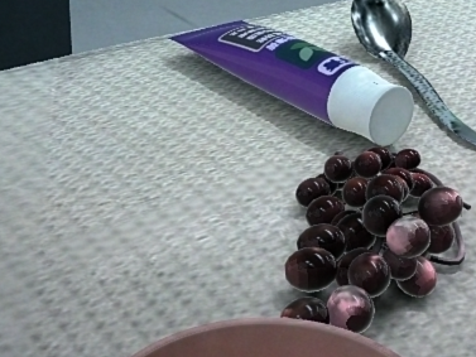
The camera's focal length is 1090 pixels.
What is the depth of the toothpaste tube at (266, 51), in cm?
61.8
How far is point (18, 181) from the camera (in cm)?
48.7
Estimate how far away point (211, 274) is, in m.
0.438
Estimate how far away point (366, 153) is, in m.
0.487
